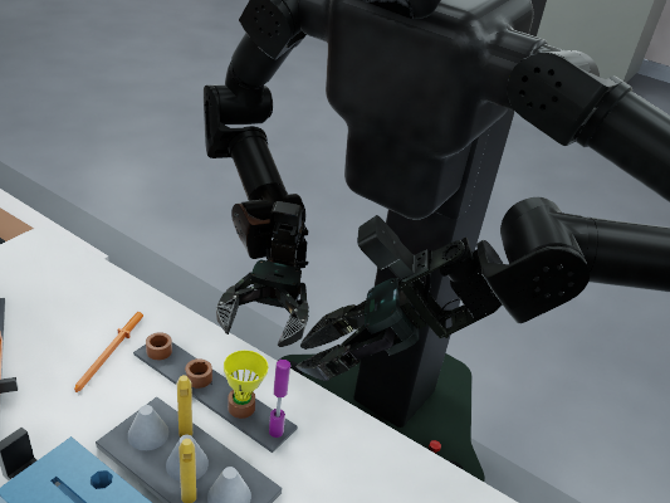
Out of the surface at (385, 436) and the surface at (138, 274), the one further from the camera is the surface at (138, 274).
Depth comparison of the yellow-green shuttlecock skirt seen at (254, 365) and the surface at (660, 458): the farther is the surface at (660, 458).
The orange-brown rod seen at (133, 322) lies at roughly 1.165 metres from the camera.
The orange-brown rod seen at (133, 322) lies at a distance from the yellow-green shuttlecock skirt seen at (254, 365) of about 0.271 metres.
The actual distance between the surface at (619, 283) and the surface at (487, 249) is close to 0.153 metres.
